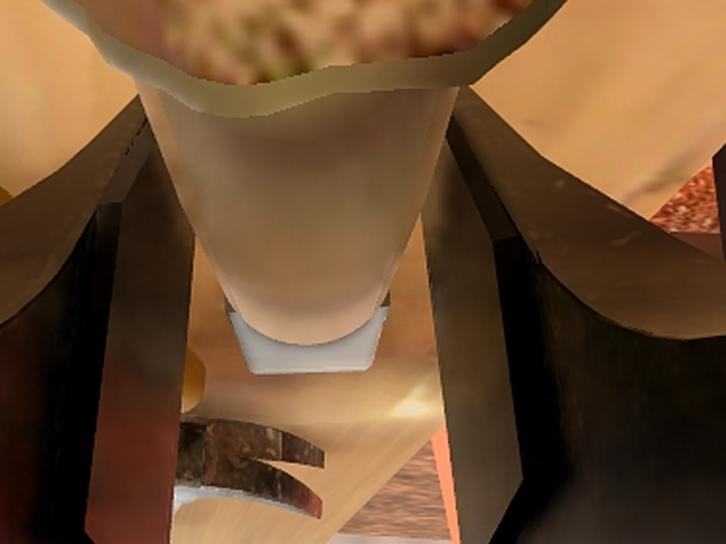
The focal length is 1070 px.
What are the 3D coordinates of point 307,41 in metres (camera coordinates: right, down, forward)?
(-0.003, -0.014, 0.062)

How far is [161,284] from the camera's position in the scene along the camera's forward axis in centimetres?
11.7

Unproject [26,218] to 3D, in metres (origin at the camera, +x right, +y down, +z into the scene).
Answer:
(-0.030, -0.005, 0.094)

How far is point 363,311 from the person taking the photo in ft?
0.540

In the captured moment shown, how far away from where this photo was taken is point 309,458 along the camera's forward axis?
40.1 cm

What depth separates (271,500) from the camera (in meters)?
0.375

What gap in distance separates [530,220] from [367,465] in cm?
35.8

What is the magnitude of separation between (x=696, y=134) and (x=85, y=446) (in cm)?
12.3

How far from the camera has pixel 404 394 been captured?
0.335 metres

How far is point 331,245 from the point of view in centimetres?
11.6

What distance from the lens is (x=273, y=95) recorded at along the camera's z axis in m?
0.064

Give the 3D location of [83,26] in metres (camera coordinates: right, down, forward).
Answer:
(-0.018, -0.016, 0.066)

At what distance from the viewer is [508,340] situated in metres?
0.088

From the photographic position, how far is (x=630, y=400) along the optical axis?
0.210 ft
